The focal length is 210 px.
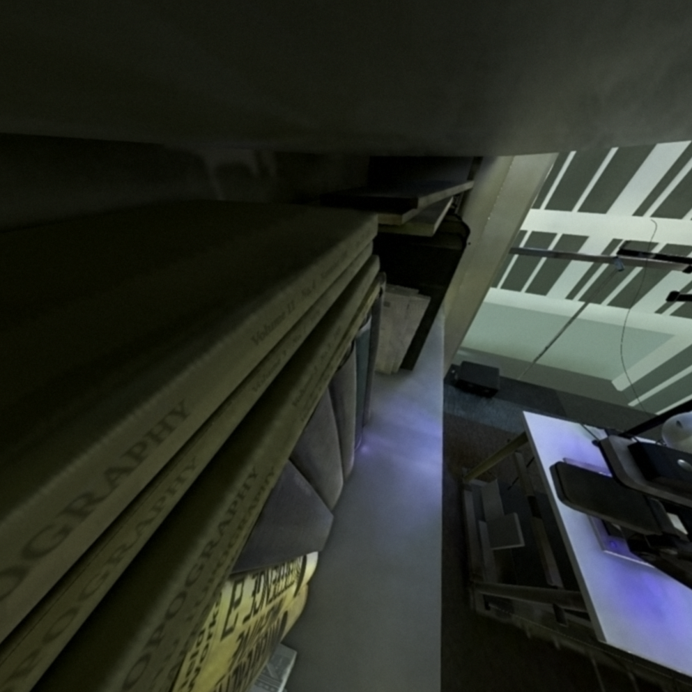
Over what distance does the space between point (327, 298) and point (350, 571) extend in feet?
1.023

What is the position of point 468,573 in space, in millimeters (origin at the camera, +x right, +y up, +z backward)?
(613, -1142, -1069)

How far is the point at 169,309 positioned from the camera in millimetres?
48

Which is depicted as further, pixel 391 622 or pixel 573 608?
pixel 573 608

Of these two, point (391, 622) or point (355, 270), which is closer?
point (355, 270)

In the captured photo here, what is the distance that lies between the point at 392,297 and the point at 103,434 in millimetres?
254

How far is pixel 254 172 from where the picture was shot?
0.760 ft

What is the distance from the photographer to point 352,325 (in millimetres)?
124

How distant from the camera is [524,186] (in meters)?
0.529

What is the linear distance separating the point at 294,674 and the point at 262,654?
14.8 cm

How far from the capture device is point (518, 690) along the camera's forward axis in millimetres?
835

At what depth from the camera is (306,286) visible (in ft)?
0.224

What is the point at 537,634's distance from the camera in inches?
36.94

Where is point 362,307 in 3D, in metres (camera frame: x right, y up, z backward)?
(0.010, 0.026, -0.139)

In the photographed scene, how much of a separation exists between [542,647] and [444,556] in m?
0.424

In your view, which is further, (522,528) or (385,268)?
(522,528)

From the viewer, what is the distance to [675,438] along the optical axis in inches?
18.77
